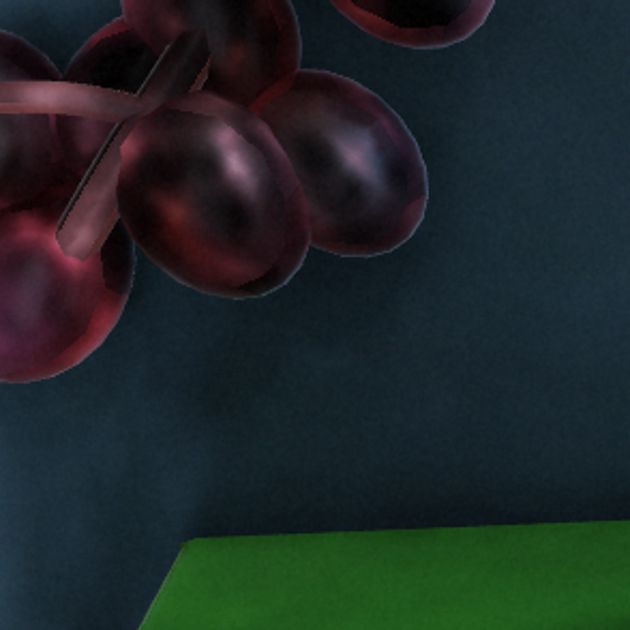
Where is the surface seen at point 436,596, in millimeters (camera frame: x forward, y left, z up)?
(137, -12, -28)

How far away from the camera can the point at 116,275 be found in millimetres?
144

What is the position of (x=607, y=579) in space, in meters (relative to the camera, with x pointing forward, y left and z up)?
(0.138, -0.029, -0.027)

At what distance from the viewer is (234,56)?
5.38 inches

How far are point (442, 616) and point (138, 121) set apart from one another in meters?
0.055

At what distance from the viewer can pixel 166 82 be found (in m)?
0.134

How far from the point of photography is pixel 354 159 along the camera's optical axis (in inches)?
5.34

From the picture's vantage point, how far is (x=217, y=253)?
133 millimetres

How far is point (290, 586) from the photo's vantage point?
0.471 feet

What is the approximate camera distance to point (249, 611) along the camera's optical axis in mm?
138

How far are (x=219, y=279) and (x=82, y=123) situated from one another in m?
0.021

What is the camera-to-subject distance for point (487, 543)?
0.151 metres

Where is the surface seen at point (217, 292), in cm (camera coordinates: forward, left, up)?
(13.7, 0.9, 0.2)

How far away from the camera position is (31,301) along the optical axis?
0.460 feet
